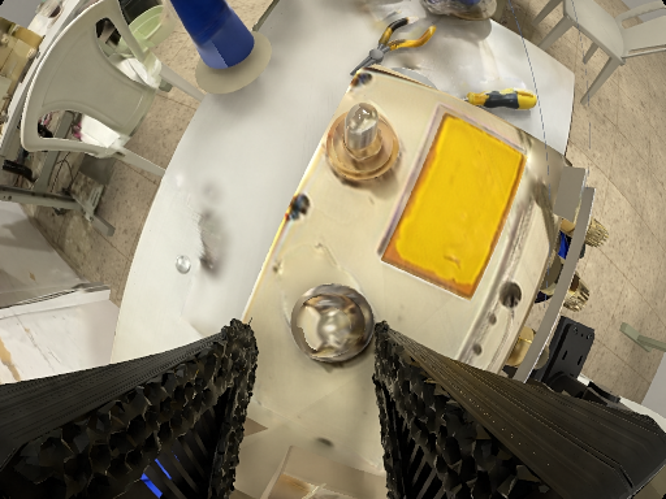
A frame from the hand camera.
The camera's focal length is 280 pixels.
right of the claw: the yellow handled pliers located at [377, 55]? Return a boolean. true
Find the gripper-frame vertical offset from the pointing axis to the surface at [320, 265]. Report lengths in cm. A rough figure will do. up 2 centimetres
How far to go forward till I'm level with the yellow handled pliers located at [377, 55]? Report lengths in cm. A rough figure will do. approx. 29 centimetres
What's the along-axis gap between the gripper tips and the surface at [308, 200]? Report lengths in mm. approx. 23 millimetres
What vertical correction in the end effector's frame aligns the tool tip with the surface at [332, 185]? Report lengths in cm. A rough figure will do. up 5 centimetres
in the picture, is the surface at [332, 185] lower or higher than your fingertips higher
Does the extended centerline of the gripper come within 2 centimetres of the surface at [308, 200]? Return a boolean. false
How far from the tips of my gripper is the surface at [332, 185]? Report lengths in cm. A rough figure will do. approx. 5 centimetres
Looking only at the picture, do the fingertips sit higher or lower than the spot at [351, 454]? higher
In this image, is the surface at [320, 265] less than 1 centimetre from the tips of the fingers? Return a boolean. false
